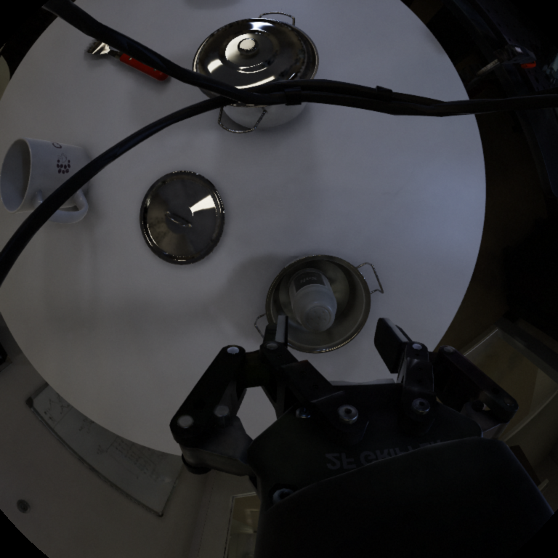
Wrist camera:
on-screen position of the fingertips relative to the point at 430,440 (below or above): above
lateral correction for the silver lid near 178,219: left
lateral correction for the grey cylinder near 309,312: left
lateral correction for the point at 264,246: left
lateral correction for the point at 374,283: right
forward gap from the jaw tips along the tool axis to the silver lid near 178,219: 90 mm
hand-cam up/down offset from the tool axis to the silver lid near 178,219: up by 72 mm
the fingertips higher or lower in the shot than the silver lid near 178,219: lower
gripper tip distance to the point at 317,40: 296 mm
